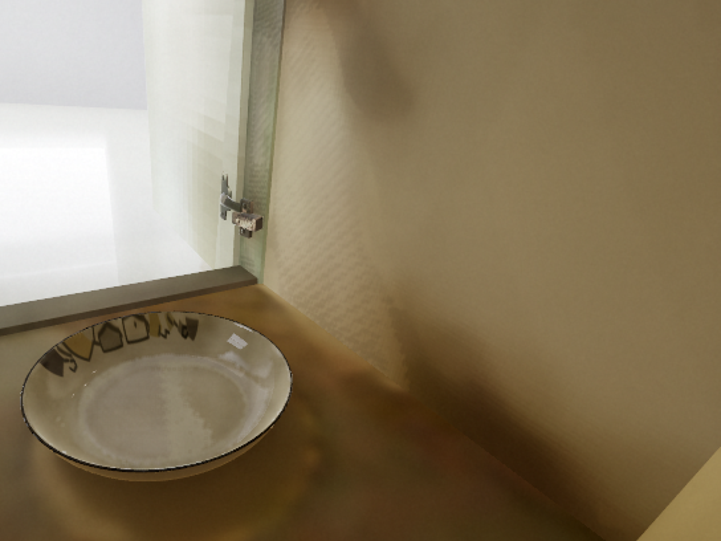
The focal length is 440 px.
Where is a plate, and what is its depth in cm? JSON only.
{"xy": [93, 391], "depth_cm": 37.0}
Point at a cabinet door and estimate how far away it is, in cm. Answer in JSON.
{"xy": [203, 155], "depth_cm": 62.8}
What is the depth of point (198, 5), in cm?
55.1
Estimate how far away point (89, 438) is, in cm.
32.7
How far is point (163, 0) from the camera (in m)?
0.639
